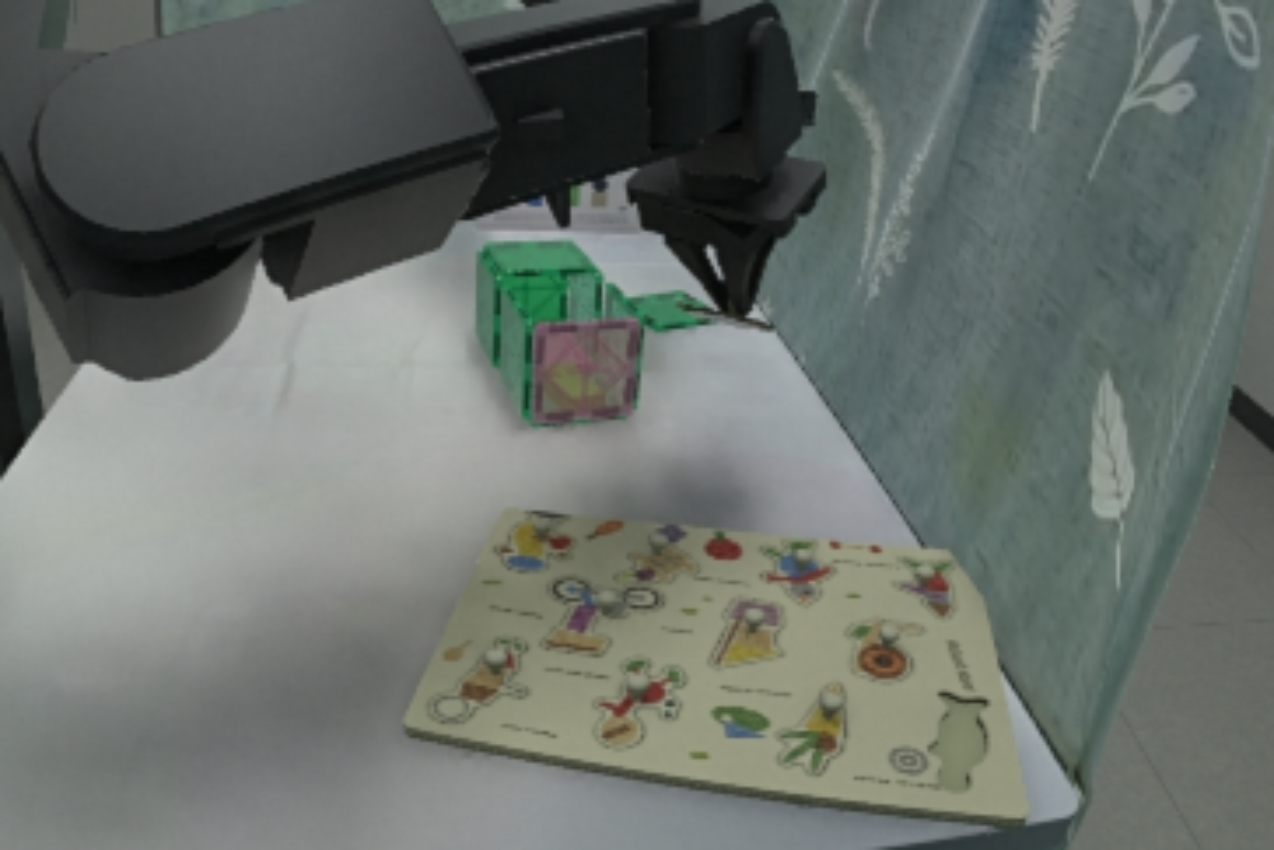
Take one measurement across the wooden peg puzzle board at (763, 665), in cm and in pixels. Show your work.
Physical size ≈ 29.1 cm
Edges: (444, 630), (1004, 692)
Apparent size = √((1004 − 444)² + (692 − 630)²) = 563 px
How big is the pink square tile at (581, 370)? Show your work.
Physical size ≈ 7.5 cm
Edges: (532, 370), (637, 370)
Apparent size = 637 − 532 = 105 px
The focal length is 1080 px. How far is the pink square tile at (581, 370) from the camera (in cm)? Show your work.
Distance from the camera = focal length × physical size ÷ apparent size = 1080 × 7.5 ÷ 105 = 77.1 cm
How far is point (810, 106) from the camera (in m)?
0.648
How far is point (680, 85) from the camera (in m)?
0.490
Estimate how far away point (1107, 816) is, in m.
1.360
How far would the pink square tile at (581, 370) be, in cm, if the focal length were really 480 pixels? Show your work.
Distance from the camera = focal length × physical size ÷ apparent size = 480 × 7.5 ÷ 105 = 34.3 cm
